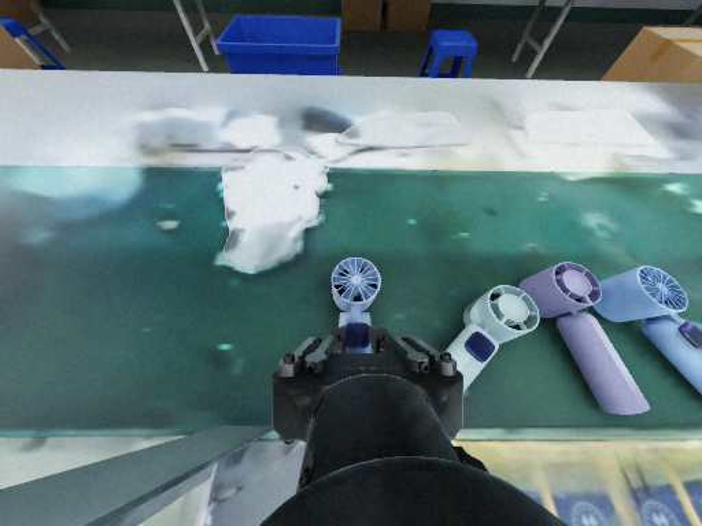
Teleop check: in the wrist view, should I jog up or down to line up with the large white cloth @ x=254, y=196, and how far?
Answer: 165 mm up
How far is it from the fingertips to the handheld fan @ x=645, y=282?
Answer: ~330 mm
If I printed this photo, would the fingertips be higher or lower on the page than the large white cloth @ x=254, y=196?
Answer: lower
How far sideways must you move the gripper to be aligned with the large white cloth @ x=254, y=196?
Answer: 150 mm to the left
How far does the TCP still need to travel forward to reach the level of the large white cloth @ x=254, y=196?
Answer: ~122 mm
